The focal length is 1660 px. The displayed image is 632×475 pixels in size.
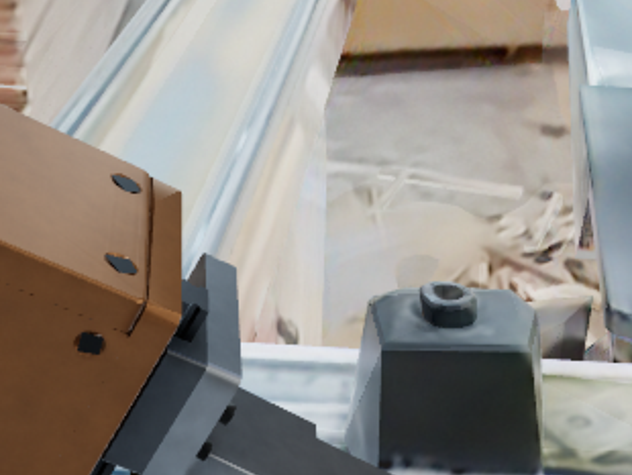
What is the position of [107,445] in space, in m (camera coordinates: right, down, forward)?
(-0.032, 0.032, 0.262)

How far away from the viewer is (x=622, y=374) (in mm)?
440

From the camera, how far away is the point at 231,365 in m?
0.264

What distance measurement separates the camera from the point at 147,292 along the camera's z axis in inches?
9.98

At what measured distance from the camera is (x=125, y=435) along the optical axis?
0.868 ft

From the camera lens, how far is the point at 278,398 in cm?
44.1

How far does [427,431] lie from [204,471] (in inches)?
5.07

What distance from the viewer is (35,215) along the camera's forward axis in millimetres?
255

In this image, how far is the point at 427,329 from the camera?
1.297 feet

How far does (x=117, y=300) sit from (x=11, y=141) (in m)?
0.037

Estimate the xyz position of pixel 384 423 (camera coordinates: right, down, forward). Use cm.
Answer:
(1.6, 4.4, 39.6)

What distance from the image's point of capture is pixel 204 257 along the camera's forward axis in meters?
0.290

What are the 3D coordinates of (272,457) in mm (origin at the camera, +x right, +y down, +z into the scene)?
(-8, 38, 286)

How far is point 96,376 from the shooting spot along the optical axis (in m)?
0.255
